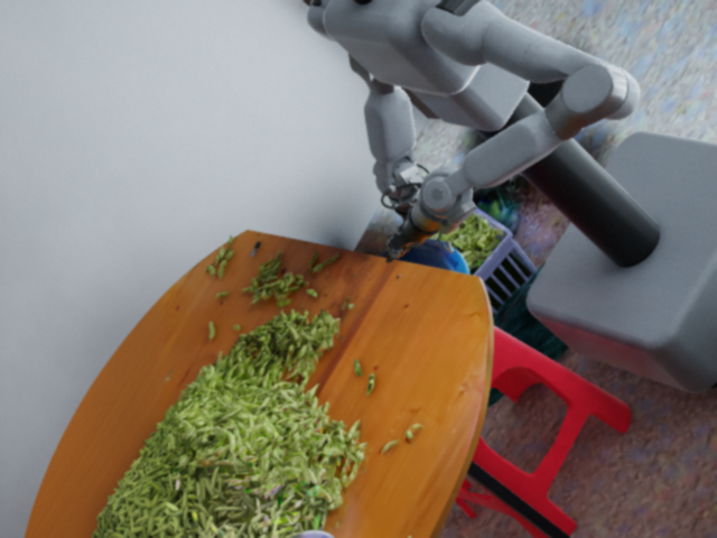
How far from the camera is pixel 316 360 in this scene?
3.54 m

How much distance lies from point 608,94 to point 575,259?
1047 mm

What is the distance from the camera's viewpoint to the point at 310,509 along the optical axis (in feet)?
10.76

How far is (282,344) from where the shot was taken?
362.5 cm

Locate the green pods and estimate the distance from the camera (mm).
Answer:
[281, 295], 3759 mm

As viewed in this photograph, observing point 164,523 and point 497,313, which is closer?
point 164,523

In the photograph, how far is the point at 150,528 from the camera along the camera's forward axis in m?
3.35

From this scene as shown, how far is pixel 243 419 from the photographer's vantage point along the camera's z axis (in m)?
3.43

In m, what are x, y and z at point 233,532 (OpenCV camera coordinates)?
(-0.236, 0.498, 3.288)

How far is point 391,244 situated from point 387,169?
72.7 centimetres

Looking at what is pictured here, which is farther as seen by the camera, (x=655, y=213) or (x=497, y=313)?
(x=497, y=313)

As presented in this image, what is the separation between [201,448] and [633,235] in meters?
1.08

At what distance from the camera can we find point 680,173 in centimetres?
391.7

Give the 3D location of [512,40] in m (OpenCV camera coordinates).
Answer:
(0.276, -0.409, 3.123)

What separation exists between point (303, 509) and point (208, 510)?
0.612ft

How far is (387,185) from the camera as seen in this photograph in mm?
4080

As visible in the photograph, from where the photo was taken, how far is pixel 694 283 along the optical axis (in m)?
3.70

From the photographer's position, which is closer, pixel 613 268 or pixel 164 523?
pixel 164 523
